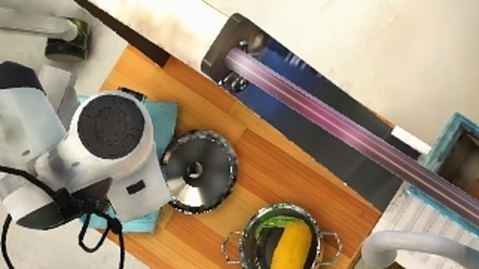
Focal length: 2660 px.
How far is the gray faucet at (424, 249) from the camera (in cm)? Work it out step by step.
True span ≈ 11.8 cm
Edges: (361, 249), (474, 249)
Apparent span = 474 - 361 = 113 px
Depth = focal length × true span / apparent span = 2660 × 11.8 / 113 = 277.8 cm
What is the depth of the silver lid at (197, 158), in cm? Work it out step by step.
True span ≈ 9.7 cm
Edges: (191, 130), (209, 210)
Apparent span = √((209 - 191)² + (210 - 130)²) = 82 px
Depth = focal length × true span / apparent span = 2660 × 9.7 / 82 = 314.7 cm
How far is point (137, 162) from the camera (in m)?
2.798
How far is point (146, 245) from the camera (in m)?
3.067
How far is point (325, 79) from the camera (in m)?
2.702
